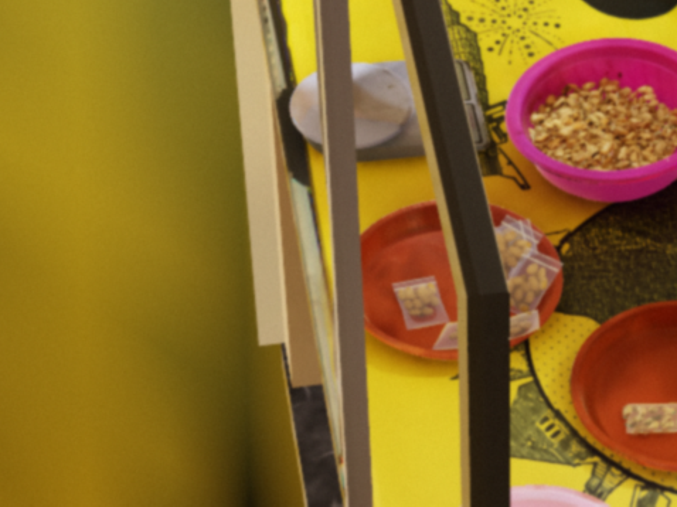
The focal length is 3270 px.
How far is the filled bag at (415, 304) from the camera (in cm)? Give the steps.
Actual span ≈ 4.6 cm
Edges: (402, 309), (440, 296)
Span in the image = √((440 − 402)² + (309 − 296)²) = 40 px
Depth = focal length × actual span / span in the image = 3270 × 4.6 / 40 = 376.0 cm
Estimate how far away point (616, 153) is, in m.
3.859
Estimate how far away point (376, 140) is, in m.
3.887
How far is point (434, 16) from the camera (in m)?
2.119
